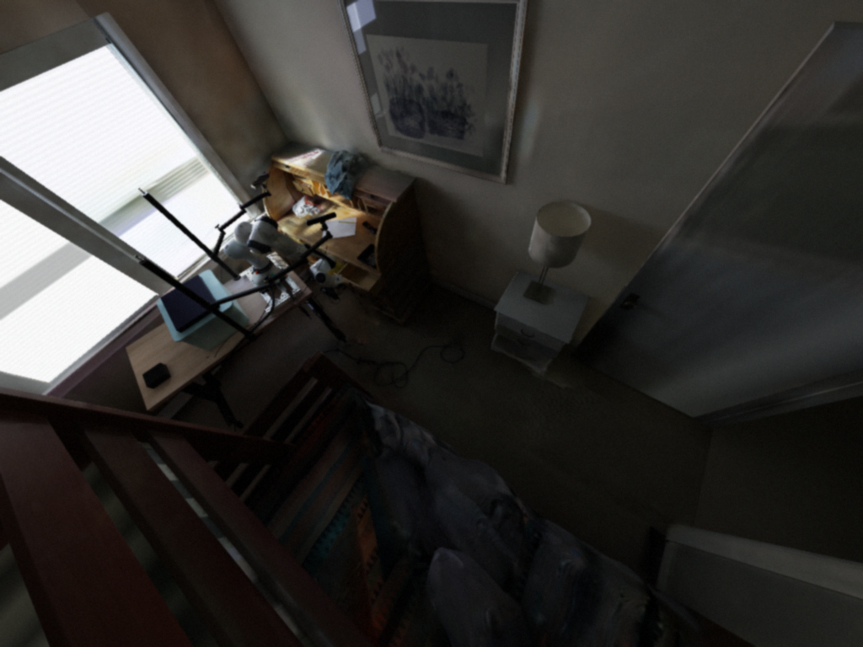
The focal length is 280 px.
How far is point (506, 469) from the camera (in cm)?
202.7
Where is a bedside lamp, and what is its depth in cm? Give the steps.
Location: (565, 232)
Endpoints: (527, 297), (571, 203)
Apparent size = √((571 − 527)² + (297 − 203)²) = 104 px
Physical size ≈ 64.0 cm
Depth = focal length × physical size / apparent size = 280 × 64.0 / 104 = 172.3 cm
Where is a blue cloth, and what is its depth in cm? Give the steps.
Location: (340, 164)
Endpoints: (337, 191), (351, 154)
Apparent size = √((351 − 337)² + (191 − 154)²) = 40 px
Physical size ≈ 26.9 cm
Depth = focal length × physical size / apparent size = 280 × 26.9 / 40 = 188.3 cm
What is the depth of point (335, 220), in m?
2.406
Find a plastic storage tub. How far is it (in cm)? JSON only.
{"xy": [211, 332], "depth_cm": 181.0}
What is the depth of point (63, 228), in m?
1.571
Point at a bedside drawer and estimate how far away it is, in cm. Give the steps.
Location: (513, 336)
Endpoints: (495, 327), (555, 355)
Apparent size = √((555 − 495)² + (355 − 327)²) = 66 px
Physical size ≈ 45.1 cm
Depth = focal length × physical size / apparent size = 280 × 45.1 / 66 = 191.3 cm
